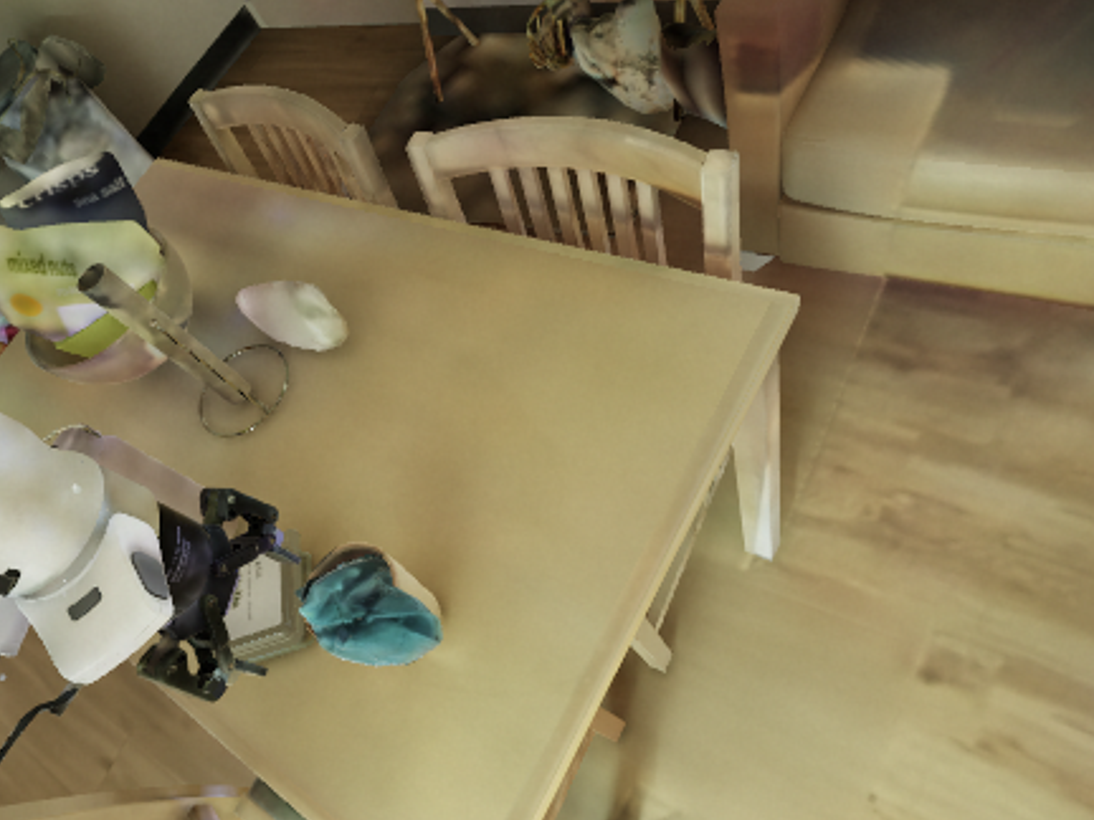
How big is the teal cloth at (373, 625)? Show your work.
Actual size ≈ 11.7 cm
Edges: (324, 573), (409, 662)
Apparent size = sqrt((409 - 324)^2 + (662 - 573)^2) = 123 px
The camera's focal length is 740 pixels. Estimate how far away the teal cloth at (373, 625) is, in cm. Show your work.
Depth = focal length * actual size / apparent size = 740 * 11.7 / 123 = 70.4 cm
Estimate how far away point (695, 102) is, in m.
1.901
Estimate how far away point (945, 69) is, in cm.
127.0
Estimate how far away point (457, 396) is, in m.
0.950
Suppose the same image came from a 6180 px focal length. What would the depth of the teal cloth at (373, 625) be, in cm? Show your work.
Depth = focal length * actual size / apparent size = 6180 * 11.7 / 123 = 587.9 cm
